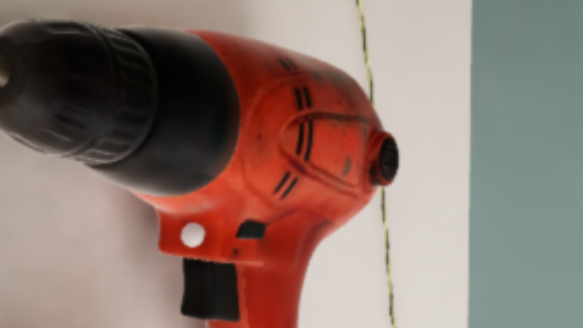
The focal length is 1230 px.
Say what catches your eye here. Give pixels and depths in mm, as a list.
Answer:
- red black drill [204, 127]: 401 mm

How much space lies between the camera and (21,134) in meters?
0.352

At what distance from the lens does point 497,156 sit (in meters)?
1.533

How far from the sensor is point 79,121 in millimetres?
357

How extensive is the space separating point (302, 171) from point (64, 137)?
0.125m

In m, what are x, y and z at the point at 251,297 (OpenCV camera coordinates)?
(-0.015, 0.051, 0.474)

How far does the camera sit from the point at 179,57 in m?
0.397

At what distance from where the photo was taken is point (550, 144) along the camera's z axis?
1.511 meters

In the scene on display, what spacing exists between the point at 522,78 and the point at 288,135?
3.736 feet

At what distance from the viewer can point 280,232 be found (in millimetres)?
476

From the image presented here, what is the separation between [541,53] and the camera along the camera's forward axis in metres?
1.543

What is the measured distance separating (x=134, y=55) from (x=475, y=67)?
48.44 inches

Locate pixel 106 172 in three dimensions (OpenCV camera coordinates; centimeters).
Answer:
(-6.0, 0.3, 39.6)

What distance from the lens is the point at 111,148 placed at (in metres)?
0.376
